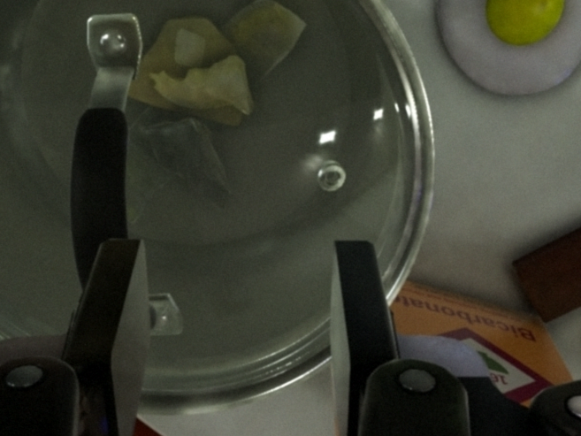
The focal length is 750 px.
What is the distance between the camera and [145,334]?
13.3cm

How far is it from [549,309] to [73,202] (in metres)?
0.247

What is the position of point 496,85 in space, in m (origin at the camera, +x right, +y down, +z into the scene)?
(0.084, -0.054, 0.311)

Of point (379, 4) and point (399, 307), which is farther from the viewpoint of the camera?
point (399, 307)

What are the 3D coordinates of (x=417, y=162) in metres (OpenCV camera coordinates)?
(0.038, -0.017, 0.227)

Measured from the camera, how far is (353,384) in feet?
0.328

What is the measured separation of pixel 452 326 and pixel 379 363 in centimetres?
23.5

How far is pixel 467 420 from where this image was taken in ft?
0.281

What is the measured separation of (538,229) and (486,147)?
0.048 m

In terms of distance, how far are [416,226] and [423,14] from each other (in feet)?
0.361

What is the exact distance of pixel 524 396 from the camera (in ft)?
0.957

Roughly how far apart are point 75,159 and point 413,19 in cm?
17.6

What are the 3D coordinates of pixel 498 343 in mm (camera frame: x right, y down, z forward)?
(89, 54, 323)

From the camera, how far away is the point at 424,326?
0.318m

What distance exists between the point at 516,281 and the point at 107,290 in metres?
0.276

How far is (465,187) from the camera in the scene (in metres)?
0.335

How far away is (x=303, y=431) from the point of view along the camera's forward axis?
1.290 ft

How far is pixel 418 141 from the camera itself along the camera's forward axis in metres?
0.224

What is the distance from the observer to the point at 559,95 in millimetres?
318
